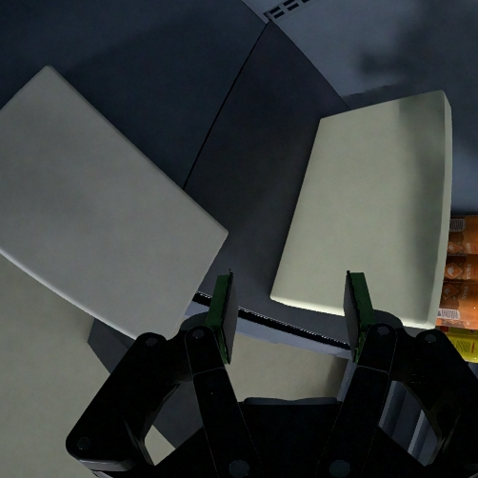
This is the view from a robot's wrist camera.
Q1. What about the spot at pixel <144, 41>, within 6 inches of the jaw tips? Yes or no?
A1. no

